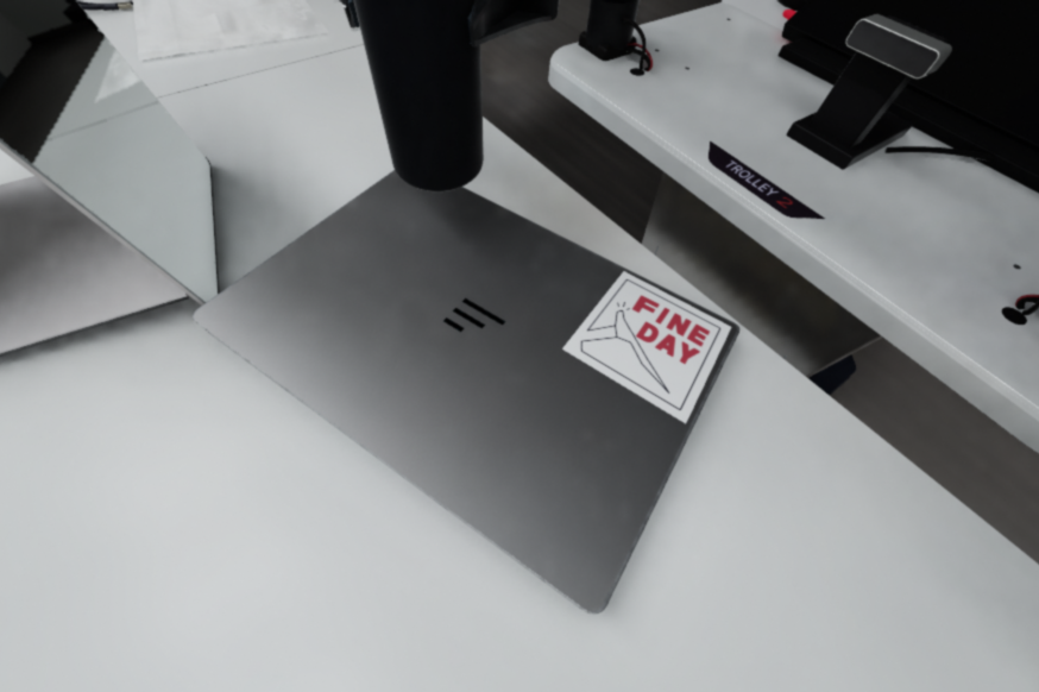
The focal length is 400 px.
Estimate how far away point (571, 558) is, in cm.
21.4
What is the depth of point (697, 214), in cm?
62.3
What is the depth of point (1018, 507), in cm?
104.2
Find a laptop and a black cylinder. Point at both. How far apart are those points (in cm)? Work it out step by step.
Laptop: at (436, 383), depth ≈ 26.1 cm
Black cylinder: at (405, 54), depth ≈ 20.4 cm
Offset in the image plane ≈ 16.7 cm
Depth offset = 26.1 - 20.4 = 5.7 cm
Straight-line distance = √(offset in the image plane² + depth offset²) = √(16.7² + 5.7²) = 17.6 cm
